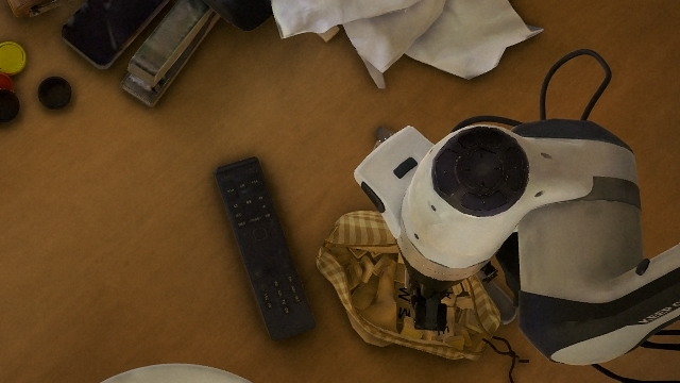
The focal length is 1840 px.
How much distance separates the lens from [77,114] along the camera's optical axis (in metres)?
1.76

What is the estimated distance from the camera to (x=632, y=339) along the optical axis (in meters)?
1.38

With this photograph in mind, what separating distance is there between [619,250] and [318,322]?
42.3 cm

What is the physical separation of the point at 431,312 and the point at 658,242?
0.30 metres

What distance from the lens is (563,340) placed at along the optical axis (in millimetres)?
1372

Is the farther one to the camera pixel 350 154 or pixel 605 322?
pixel 350 154

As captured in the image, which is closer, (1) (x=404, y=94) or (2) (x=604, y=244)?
(2) (x=604, y=244)

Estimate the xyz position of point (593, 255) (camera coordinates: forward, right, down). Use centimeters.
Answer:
(137.3, 18.9, 4.8)

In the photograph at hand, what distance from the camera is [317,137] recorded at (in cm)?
177.4

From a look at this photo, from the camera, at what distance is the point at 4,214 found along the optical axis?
1726mm

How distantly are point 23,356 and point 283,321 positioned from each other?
0.24m

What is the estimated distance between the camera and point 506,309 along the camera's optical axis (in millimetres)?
1741

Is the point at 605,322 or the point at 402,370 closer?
the point at 605,322

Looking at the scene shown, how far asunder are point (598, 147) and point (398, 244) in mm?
198

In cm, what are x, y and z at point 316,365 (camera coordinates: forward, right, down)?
(171.5, -2.2, 16.2)

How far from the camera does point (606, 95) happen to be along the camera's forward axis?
181.3cm

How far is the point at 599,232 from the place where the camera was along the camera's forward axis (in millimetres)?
1378
